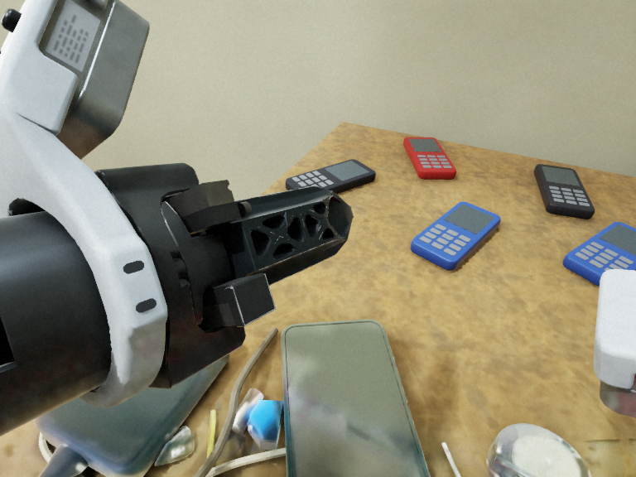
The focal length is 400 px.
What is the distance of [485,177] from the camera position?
0.537 metres

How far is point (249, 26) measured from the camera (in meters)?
0.682

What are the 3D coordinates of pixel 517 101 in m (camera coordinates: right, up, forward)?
(0.294, 0.202, 0.592)

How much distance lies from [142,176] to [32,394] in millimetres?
58

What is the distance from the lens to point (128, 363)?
0.094 meters

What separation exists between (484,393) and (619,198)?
0.377 metres

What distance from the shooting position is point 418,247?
0.394m

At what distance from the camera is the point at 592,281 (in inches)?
14.69

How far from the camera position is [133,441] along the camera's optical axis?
0.728 feet

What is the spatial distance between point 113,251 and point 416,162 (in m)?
0.494

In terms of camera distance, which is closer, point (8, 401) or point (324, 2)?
point (8, 401)

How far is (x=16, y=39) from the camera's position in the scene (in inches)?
3.57

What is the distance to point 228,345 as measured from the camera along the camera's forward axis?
124 mm

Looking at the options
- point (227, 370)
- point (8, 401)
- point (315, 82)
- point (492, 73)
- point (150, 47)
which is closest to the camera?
point (8, 401)

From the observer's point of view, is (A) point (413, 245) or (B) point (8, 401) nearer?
(B) point (8, 401)

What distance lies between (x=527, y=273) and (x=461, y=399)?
6.56 inches

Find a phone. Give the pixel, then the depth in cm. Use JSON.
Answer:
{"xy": [459, 227], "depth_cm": 41.9}

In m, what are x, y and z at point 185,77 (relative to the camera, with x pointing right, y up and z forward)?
(-0.259, 0.315, 0.788)
